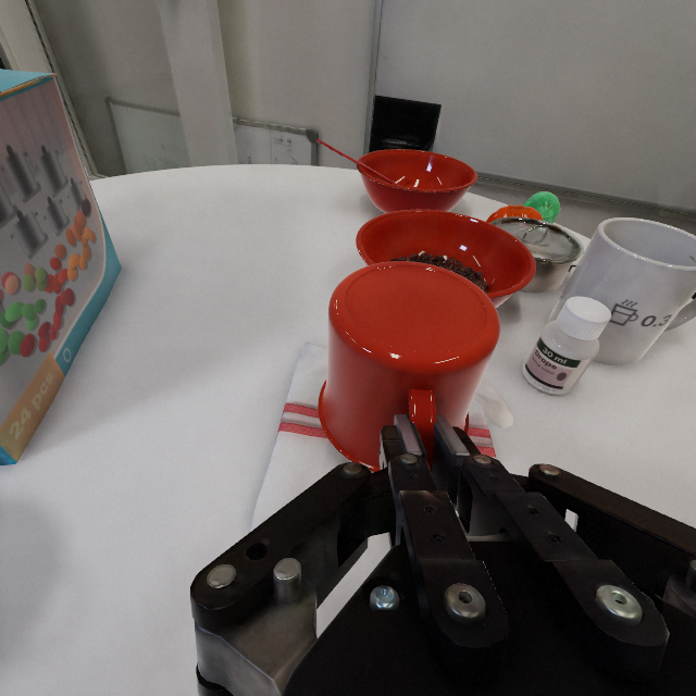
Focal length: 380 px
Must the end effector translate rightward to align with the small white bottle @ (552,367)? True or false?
true

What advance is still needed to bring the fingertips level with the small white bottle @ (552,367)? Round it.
11 cm

